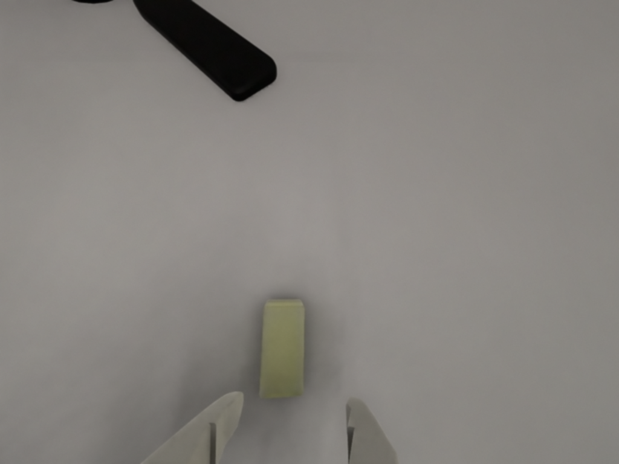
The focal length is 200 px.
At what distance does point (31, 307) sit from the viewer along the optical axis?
0.329ft

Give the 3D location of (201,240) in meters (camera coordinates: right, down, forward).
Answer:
(-0.063, 0.005, 0.116)

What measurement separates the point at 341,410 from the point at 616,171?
0.29m

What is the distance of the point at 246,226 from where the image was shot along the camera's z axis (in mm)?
120

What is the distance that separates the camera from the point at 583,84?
0.18 m

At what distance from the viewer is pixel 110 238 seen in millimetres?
110

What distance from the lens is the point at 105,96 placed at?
0.399 ft

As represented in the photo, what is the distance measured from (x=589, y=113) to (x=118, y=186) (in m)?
0.36

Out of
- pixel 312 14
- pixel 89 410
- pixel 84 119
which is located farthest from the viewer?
pixel 312 14

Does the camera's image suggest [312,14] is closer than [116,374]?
No

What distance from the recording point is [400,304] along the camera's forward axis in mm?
125

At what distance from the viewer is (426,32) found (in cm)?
16.3

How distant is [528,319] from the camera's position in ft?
0.44

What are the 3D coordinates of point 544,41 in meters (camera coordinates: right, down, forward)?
(0.211, -0.171, 0.179)

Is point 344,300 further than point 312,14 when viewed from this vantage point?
No

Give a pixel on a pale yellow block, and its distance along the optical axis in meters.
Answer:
[277, 356], 0.093 meters

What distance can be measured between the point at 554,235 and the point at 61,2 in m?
0.37

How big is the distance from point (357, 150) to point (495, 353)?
160mm
